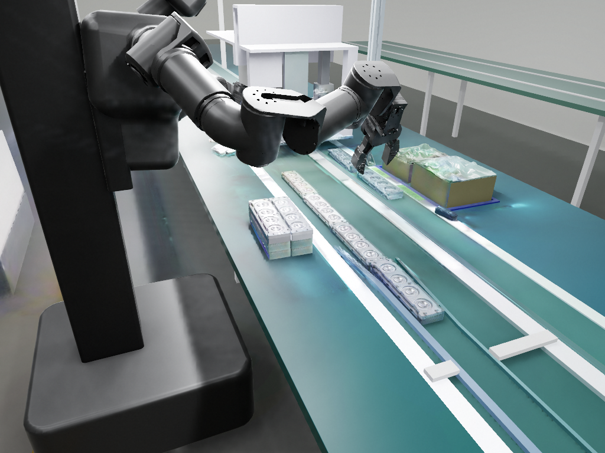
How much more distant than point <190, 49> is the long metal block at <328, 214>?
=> 0.39 m
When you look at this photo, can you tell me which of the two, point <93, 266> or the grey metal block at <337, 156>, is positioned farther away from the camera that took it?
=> the grey metal block at <337, 156>
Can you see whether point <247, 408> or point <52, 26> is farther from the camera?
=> point <247, 408>
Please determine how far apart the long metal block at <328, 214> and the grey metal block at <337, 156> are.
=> 0.49 m
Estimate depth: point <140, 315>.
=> 1.53 m
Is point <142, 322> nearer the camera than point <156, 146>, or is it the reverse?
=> point <156, 146>
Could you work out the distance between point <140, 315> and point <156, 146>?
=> 0.68 m
